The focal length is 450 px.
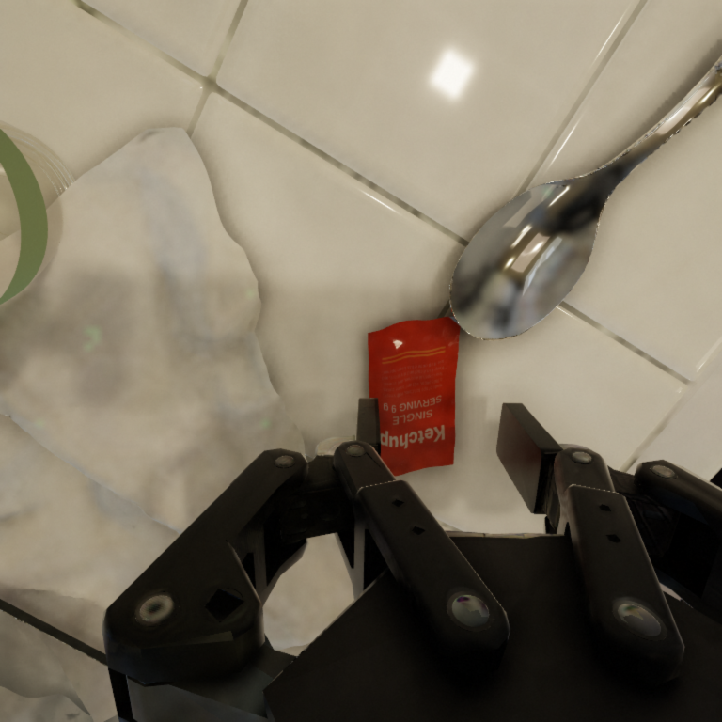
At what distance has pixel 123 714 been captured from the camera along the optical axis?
73mm

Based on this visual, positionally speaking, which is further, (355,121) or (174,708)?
(355,121)

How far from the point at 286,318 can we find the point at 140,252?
0.056m

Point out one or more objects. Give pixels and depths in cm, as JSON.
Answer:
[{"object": "metal utensil", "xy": [525, 274], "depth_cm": 16.9}]

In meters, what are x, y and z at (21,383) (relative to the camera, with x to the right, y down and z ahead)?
(-0.107, 0.007, 0.141)

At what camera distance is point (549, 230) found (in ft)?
0.545

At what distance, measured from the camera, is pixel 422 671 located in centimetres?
6.5

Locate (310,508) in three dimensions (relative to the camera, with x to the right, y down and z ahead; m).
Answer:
(-0.013, 0.038, 0.114)

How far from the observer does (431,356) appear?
0.176 meters

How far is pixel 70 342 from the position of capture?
149mm

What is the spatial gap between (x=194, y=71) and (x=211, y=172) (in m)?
0.031

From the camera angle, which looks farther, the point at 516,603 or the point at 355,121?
the point at 355,121

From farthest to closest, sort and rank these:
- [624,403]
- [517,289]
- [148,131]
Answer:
1. [624,403]
2. [517,289]
3. [148,131]

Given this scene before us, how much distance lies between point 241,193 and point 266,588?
128mm

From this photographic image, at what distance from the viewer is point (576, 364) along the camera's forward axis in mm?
185

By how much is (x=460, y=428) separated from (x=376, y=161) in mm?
112

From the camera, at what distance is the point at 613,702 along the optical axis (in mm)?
62

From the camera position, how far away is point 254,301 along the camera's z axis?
0.167m
